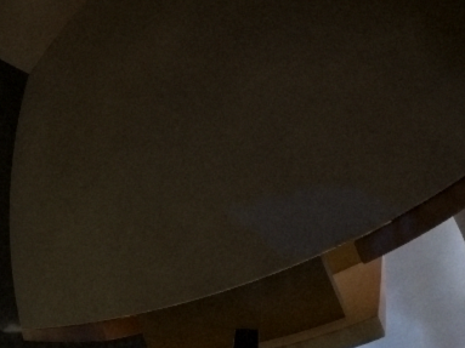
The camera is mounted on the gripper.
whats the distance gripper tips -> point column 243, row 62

17 centimeters

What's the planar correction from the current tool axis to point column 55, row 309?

left 23 centimeters; down 8 centimeters

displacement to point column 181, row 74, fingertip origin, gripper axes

left 6 centimeters; up 16 centimeters; forward 9 centimeters

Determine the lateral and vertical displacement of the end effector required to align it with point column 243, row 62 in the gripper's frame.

left 1 centimeter; up 16 centimeters

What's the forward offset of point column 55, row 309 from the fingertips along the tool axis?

9 centimeters

